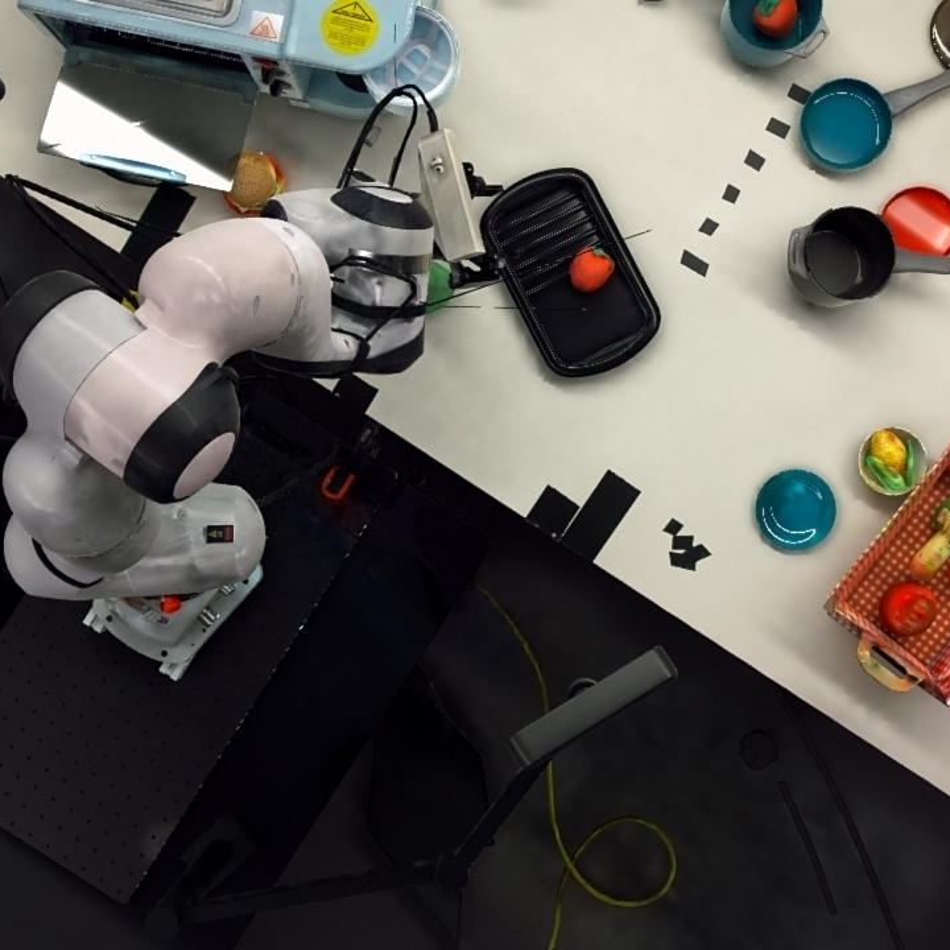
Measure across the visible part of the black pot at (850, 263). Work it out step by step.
Physical size ≈ 10.8 cm
Edges: (852, 205), (878, 292)
Size in pixels = √((878 - 852)² + (292 - 205)²) = 91 px
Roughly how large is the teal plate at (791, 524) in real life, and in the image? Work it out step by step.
Physical size ≈ 9.9 cm
Edges: (796, 469), (796, 550)
Size in pixels = 550 - 469 = 81 px
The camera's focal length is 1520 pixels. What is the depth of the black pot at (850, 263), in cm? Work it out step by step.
Distance = focal length · physical size / size in pixels = 1520 · 10.8 / 91 = 180.4 cm
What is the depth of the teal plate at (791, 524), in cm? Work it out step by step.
Distance = focal length · physical size / size in pixels = 1520 · 9.9 / 81 = 185.8 cm
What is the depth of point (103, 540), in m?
1.28
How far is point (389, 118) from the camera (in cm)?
191.1
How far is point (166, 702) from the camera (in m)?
1.88
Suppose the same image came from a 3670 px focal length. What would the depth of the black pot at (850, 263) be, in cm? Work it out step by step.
Distance = focal length · physical size / size in pixels = 3670 · 10.8 / 91 = 435.6 cm
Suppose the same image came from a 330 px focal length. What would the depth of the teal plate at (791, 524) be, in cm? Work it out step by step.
Distance = focal length · physical size / size in pixels = 330 · 9.9 / 81 = 40.3 cm
